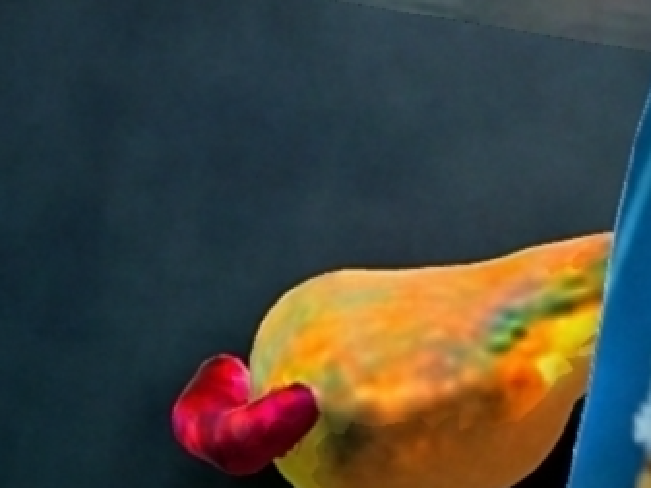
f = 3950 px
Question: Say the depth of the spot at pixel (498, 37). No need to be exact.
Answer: 0.72m

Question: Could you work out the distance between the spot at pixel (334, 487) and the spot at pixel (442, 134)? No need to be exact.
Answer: 0.09m

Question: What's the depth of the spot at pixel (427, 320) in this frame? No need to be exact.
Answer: 0.64m

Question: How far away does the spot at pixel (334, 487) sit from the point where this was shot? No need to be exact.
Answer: 0.64m

